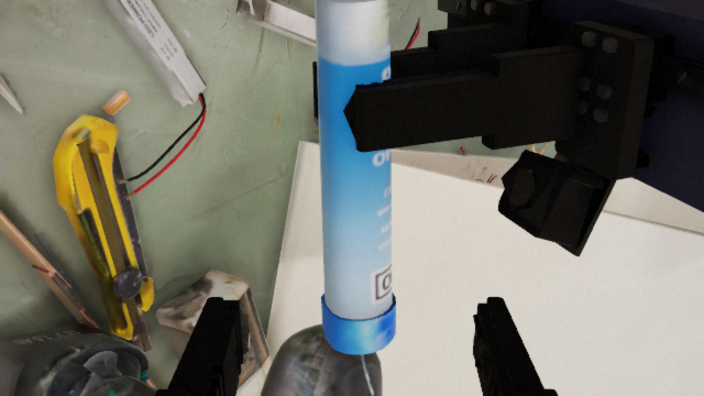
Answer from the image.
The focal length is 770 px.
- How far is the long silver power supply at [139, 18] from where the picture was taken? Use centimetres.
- 47.2cm
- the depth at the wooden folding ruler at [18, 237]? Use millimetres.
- 435mm
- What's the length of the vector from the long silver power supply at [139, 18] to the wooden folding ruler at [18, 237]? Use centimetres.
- 14.9cm
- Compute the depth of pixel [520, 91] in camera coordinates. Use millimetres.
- 203mm
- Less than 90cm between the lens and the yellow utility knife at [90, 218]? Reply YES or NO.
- YES
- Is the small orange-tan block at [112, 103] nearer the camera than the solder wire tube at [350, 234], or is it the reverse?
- the solder wire tube
